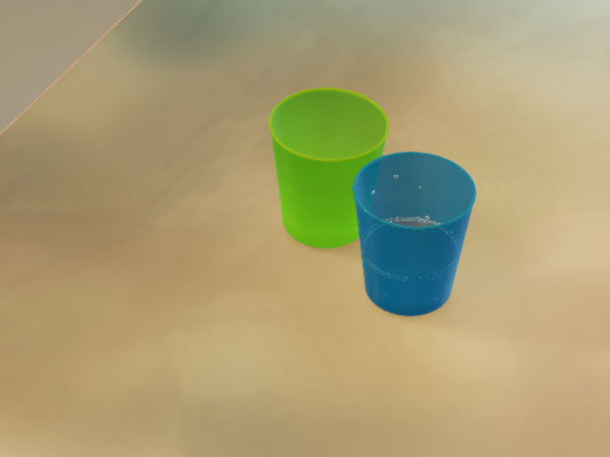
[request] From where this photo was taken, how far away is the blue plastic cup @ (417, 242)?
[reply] 6.2 ft
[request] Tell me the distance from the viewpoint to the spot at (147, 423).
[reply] 6.1 ft
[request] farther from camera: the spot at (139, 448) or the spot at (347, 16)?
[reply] The spot at (347, 16)
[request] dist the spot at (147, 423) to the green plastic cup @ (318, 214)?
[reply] 0.6 ft
